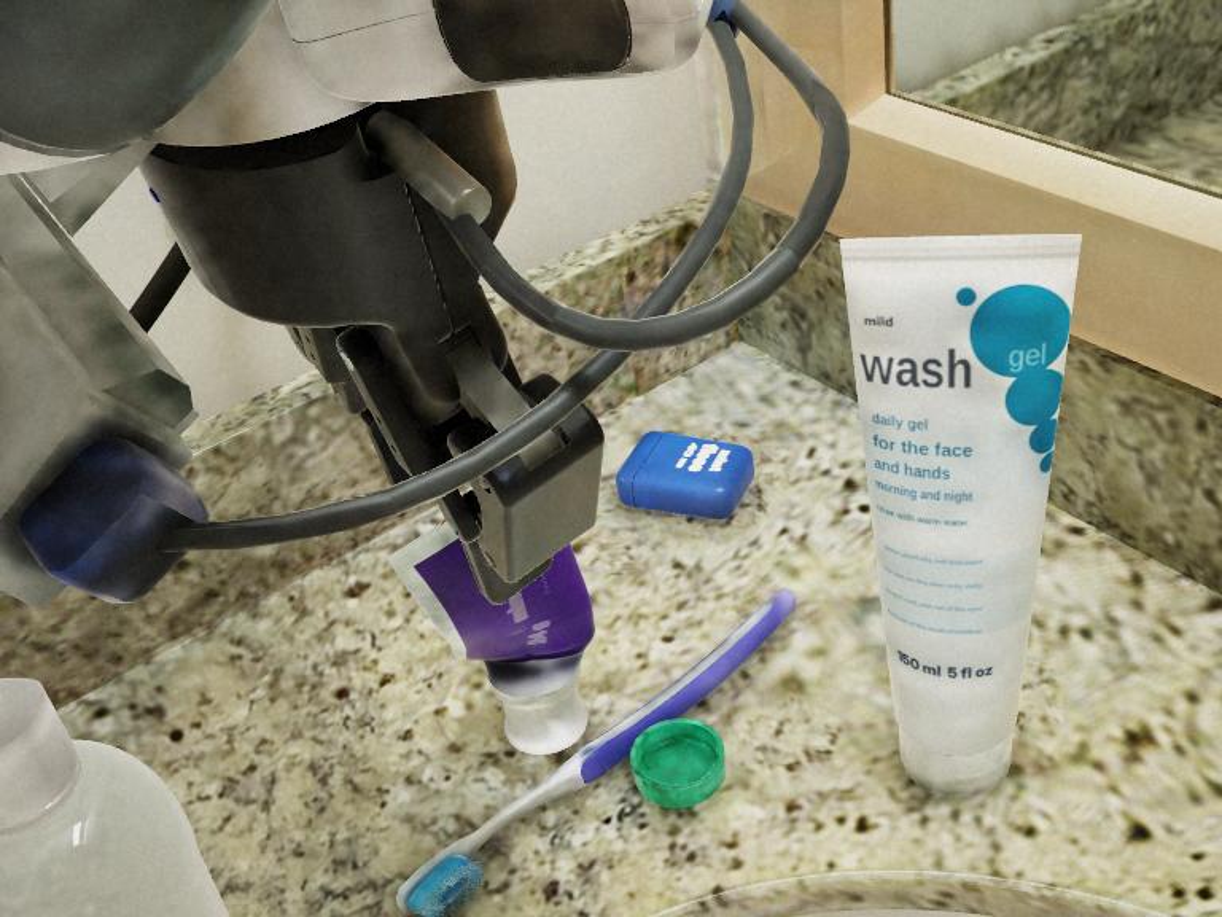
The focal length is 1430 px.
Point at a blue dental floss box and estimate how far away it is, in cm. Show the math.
Position in the image: (708, 467)
Opposite edges: (622, 465), (749, 485)
Apparent span = sqrt((749 - 622)^2 + (485 - 465)^2) = 129 px
Physical span: about 5.4 cm
Distance = focal length * physical span / apparent span = 1430 * 5.4 / 129 = 59.9 cm
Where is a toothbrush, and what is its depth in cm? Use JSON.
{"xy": [428, 884], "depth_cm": 44.8}
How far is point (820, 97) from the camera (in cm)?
26.7
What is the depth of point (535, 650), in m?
0.481
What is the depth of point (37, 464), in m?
0.210
